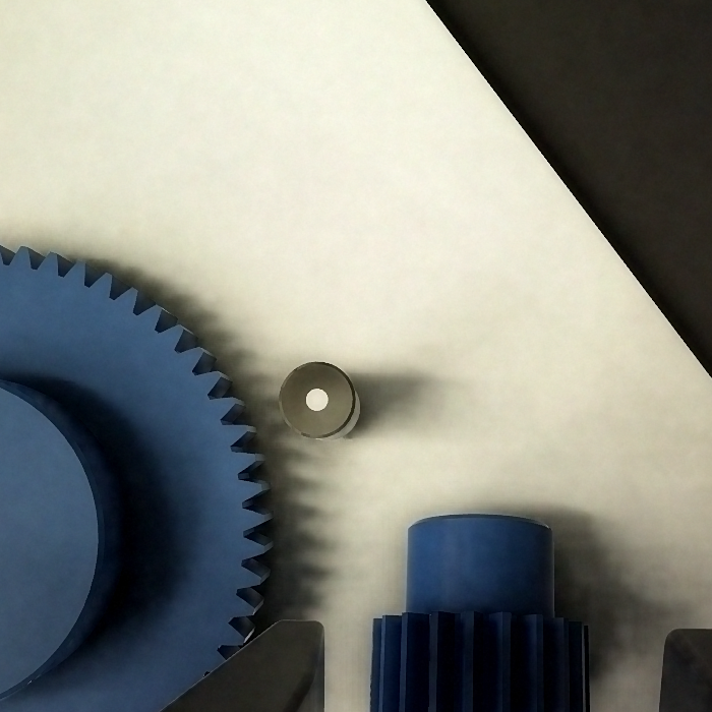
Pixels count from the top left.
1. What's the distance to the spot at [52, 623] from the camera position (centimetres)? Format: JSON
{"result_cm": 11.9}
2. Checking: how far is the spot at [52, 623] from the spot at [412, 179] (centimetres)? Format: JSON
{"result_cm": 6.3}
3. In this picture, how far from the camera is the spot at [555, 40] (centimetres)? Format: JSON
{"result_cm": 15.0}
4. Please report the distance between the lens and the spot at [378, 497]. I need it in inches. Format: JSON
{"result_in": 5.5}
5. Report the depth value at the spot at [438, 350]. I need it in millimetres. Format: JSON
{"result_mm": 140}
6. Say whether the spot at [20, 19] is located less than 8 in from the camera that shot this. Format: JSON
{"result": true}
